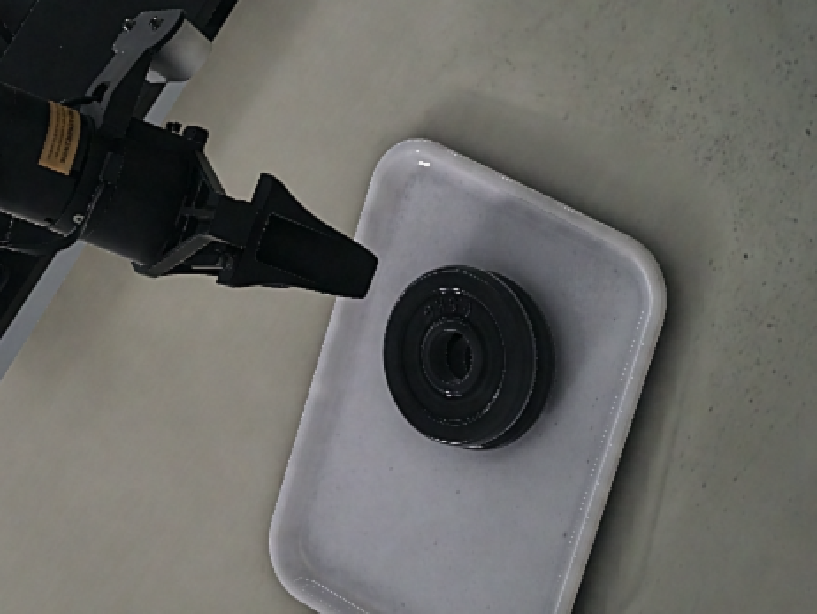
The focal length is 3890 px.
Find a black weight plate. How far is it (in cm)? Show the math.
Pixel: (508, 384)
Endpoints: (458, 265), (458, 447)
Apparent size = 447 - 265 = 182 px
Real size: about 9.3 cm
Depth = focal length * real size / apparent size = 3890 * 9.3 / 182 = 198.8 cm
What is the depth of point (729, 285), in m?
1.924
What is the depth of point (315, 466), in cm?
210.1
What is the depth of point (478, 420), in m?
1.990
